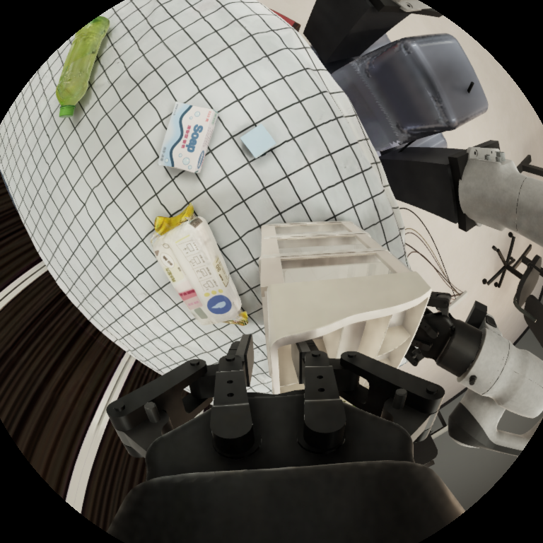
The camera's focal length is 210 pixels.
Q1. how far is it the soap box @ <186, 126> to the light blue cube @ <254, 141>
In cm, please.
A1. 9.8 centimeters or so.

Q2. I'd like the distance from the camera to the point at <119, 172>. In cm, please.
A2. It's about 27.2 centimeters away.

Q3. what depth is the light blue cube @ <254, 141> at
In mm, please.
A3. It's 244 millimeters away.

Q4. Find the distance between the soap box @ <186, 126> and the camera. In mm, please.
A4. I'd estimate 227 millimeters.

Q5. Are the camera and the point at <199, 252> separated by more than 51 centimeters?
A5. no

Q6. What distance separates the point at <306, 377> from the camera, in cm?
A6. I'd estimate 7.7 centimeters.

